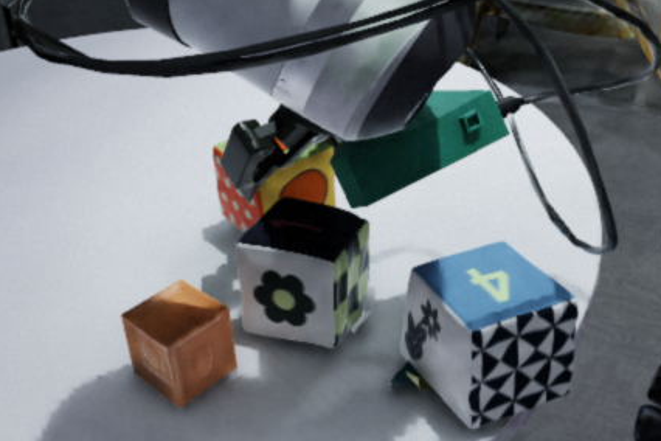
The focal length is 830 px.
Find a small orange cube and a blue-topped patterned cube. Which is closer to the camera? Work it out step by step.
Small orange cube: at (160, 329), depth ≈ 55.4 cm
Blue-topped patterned cube: at (466, 322), depth ≈ 48.5 cm
Compare the depths: 48.5 < 55.4
Closer: blue-topped patterned cube
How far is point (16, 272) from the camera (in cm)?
72.2
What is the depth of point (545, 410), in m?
1.51
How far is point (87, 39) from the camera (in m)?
1.26
